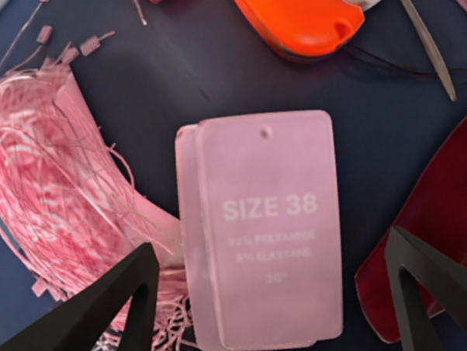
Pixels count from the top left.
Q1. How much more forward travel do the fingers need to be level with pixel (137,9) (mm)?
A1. 82 mm

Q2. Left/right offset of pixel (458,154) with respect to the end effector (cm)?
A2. Right 8.6 cm

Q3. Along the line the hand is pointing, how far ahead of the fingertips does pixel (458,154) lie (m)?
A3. 0.032 m

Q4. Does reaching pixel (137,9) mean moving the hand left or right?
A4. Left

